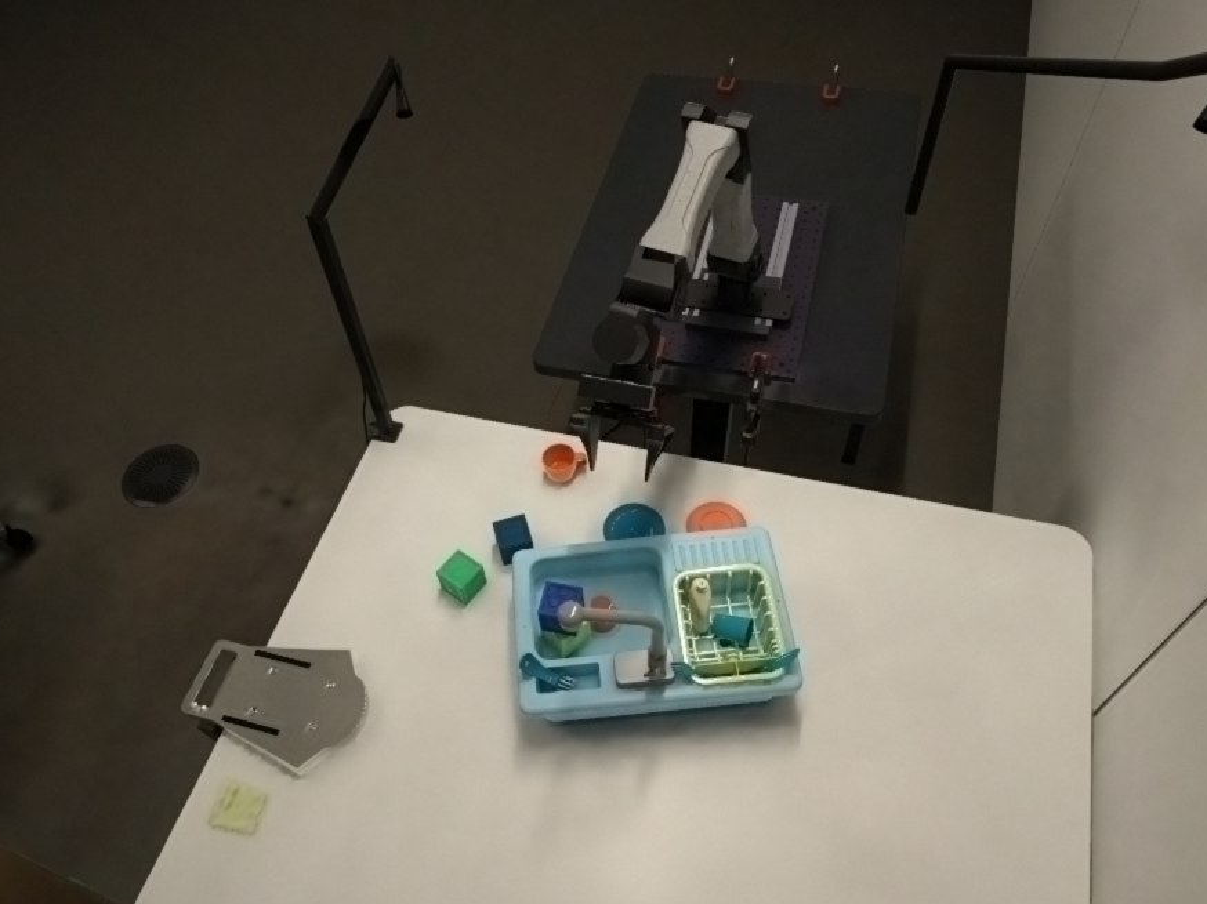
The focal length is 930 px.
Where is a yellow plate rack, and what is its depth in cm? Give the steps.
Location: (731, 674)
Opposite edges: (679, 633), (778, 617)
Apparent size = sqrt((778 - 679)^2 + (633 - 617)^2) = 100 px
Actual size ≈ 14.1 cm
Depth = focal length * actual size / apparent size = 930 * 14.1 / 100 = 131.1 cm
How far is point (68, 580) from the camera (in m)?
2.391
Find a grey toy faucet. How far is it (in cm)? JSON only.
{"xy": [629, 674], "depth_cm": 127.3}
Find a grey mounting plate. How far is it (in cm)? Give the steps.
Location: (281, 705)
Opposite edges: (258, 750), (300, 647)
Apparent size = sqrt((300 - 258)^2 + (750 - 647)^2) = 111 px
Actual size ≈ 16.8 cm
Depth = focal length * actual size / apparent size = 930 * 16.8 / 111 = 140.8 cm
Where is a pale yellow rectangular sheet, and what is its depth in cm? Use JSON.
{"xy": [231, 801], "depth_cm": 134.0}
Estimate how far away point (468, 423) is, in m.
1.698
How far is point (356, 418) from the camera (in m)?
2.608
